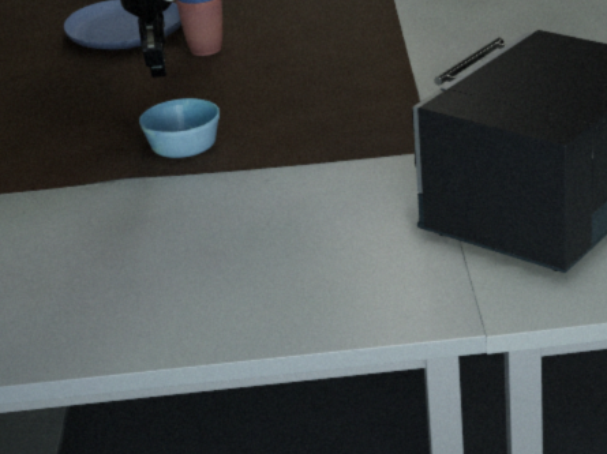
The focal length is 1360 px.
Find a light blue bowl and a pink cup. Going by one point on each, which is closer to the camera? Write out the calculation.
Light blue bowl: at (187, 120), depth ~ 210.6 cm
Pink cup: at (202, 22), depth ~ 234.0 cm
Compare the depths: 210.6 < 234.0
Closer: light blue bowl
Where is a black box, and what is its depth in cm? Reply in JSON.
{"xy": [544, 115], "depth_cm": 165.0}
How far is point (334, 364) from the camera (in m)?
1.579
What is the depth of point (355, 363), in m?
1.580
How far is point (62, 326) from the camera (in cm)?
165.3
